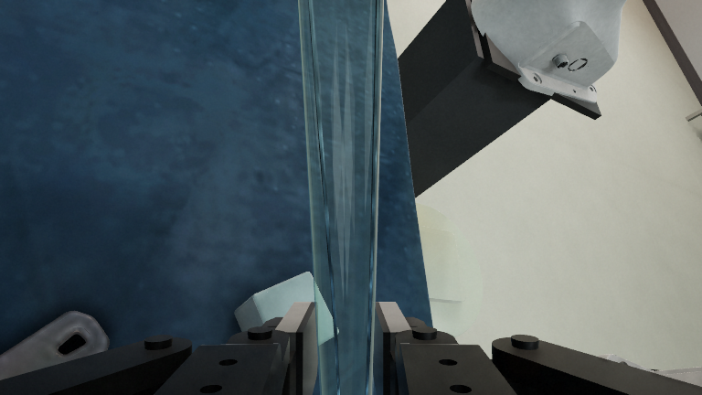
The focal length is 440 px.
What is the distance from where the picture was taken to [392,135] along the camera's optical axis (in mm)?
378

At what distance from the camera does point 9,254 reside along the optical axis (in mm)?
205

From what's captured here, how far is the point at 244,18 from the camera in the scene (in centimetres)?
35.2

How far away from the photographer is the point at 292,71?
352 mm

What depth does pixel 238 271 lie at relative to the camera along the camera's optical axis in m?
0.256

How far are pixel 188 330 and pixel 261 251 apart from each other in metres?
0.062

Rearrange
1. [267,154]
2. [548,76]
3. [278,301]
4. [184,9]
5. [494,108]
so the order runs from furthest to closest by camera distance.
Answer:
[494,108] > [548,76] > [184,9] > [267,154] > [278,301]

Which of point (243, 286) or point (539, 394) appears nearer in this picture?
point (539, 394)

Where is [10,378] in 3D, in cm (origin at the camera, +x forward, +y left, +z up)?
(6.7, 5.2, -2.8)

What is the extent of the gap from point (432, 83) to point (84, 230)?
47.7 cm

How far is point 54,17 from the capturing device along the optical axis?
0.270 m

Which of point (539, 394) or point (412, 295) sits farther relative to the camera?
point (412, 295)

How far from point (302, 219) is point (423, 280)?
102 mm

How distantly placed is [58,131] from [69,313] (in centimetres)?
10.4

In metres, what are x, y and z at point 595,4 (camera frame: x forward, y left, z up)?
(0.478, -0.267, 0.211)

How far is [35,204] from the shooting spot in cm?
22.0

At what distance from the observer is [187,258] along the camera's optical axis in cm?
24.5

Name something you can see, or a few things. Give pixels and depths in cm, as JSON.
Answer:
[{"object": "clear test tube", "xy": [341, 79], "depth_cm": 8.6}]
